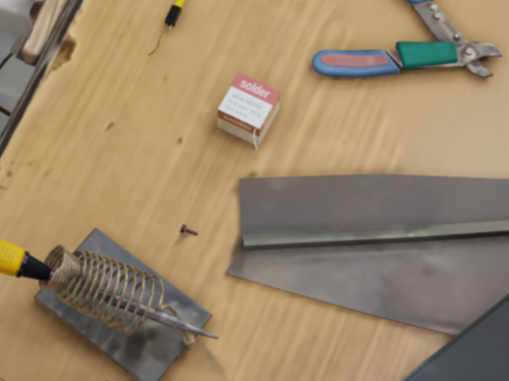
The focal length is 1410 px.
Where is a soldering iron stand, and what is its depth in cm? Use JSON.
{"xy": [130, 276], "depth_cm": 101.7}
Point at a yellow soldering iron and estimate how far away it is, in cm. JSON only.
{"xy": [17, 261], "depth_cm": 92.7}
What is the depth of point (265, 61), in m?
1.103
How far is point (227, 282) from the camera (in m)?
1.024
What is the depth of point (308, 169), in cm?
106.4
